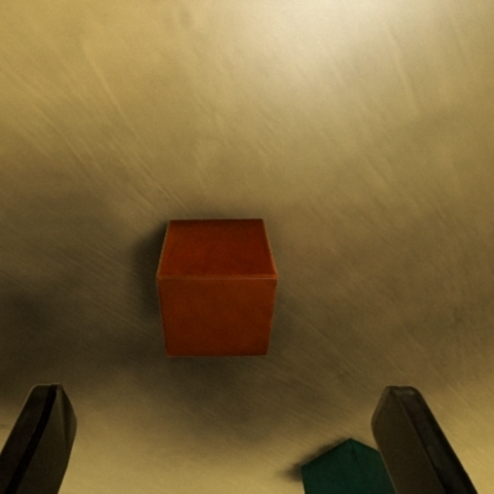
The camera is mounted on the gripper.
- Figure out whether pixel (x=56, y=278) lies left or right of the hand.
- left
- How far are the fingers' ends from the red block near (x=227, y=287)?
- 2.4 cm
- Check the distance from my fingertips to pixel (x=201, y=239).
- 4.6 cm
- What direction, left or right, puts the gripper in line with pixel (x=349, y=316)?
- right
